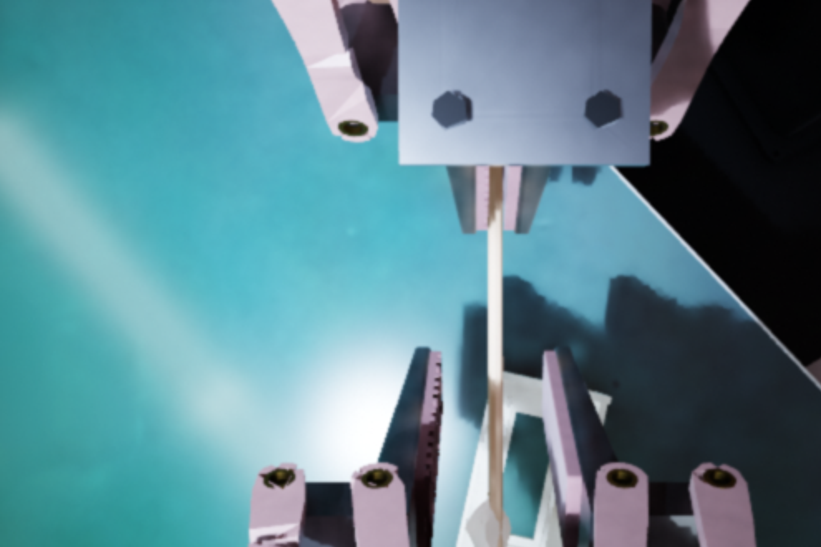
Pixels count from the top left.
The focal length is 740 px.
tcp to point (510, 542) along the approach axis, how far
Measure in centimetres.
Close to 7 cm.
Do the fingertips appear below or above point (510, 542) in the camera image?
The fingertips appear above point (510, 542) in the camera image.
